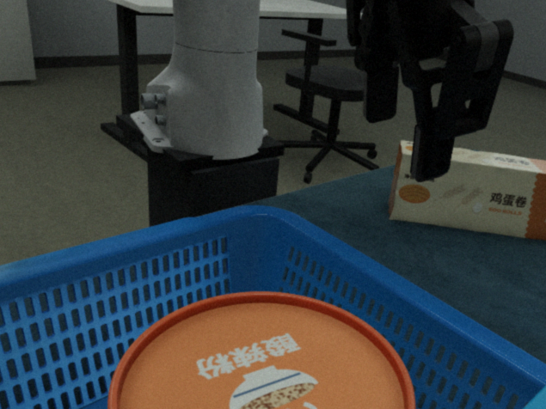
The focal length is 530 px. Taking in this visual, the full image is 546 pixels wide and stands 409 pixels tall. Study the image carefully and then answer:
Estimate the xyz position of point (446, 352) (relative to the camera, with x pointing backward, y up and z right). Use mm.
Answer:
(-288, -84, 98)

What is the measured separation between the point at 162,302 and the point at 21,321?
0.08 m

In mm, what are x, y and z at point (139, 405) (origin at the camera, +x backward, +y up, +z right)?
(-203, -75, -49)

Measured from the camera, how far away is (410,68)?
0.26 meters

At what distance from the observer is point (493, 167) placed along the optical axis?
588mm

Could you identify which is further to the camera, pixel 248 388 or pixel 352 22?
pixel 352 22

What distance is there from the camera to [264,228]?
0.39 metres

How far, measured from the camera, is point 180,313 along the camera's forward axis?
24.6cm

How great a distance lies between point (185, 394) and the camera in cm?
20.8

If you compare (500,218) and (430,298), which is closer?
(430,298)

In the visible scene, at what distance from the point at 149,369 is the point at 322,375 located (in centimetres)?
7.0

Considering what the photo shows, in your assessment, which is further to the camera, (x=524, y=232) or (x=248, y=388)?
(x=524, y=232)

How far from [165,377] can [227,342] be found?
31 mm

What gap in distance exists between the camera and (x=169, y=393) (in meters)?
0.21

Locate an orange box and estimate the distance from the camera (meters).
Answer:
[538,198], 0.594 meters

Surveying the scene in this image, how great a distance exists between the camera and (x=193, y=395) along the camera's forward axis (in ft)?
0.68

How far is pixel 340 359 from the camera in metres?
0.23

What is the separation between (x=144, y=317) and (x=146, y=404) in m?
0.16
